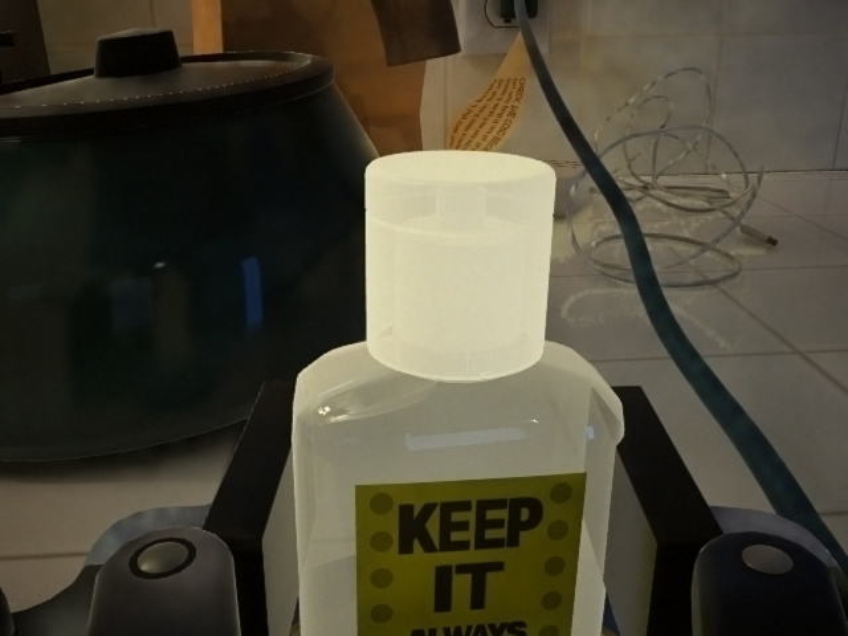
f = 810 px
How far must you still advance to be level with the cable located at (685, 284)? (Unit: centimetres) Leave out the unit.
28.7
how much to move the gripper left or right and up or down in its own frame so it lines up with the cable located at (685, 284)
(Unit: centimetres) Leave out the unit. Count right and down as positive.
(13.0, 7.1)
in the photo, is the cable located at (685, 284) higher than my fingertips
yes
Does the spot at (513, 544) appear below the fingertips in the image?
yes
